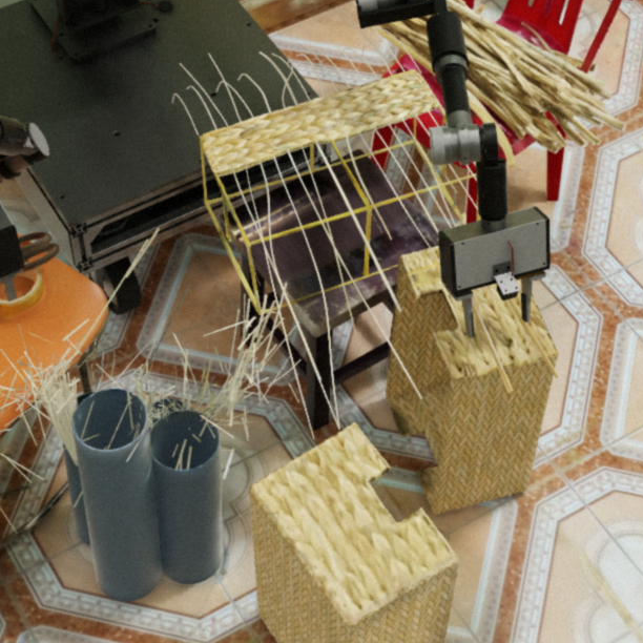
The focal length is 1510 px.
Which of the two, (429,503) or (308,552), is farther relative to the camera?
(429,503)

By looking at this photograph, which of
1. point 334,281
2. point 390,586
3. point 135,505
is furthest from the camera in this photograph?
point 334,281

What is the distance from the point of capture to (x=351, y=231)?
8.244 feet

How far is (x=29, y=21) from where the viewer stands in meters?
2.751

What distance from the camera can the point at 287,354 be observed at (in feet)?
8.691

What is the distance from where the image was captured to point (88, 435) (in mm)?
2226

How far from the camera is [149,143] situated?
8.437ft

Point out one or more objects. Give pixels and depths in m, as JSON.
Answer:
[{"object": "loose straw", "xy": [597, 112], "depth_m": 2.608}, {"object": "woven straw block", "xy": [322, 554], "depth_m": 2.064}, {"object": "reeds", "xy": [229, 384], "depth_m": 2.178}]

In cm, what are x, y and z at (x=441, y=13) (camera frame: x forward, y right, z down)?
(222.5, 17.7, -45.3)

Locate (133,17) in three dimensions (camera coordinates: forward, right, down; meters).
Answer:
(2.740, -0.339, -0.550)

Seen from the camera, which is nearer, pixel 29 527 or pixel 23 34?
pixel 29 527

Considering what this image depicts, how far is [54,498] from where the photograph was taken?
2.546 metres

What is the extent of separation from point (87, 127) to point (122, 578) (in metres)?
0.768

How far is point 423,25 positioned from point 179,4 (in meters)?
0.451

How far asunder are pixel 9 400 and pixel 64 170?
523 millimetres

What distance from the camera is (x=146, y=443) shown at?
2163 millimetres

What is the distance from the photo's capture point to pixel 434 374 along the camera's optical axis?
2.681 metres

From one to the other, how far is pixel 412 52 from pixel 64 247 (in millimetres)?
730
